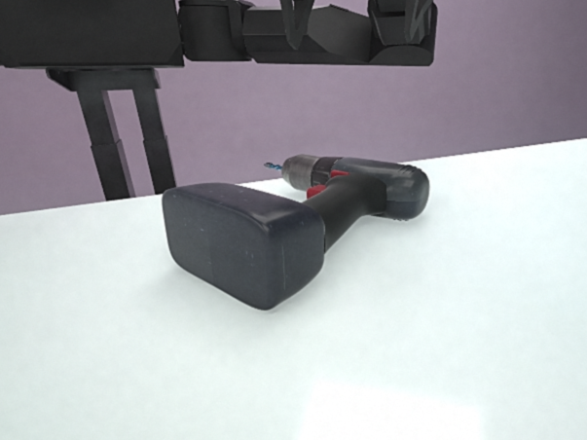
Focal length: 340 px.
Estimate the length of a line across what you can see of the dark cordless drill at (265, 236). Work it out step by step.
Actual size ≈ 21.1 cm
Endpoints: (174, 261), (429, 193)
Apparent size = √((429 - 174)² + (261 - 193)²) = 264 px
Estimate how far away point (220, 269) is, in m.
0.21
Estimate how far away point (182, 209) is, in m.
0.21
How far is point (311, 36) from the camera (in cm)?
58.3
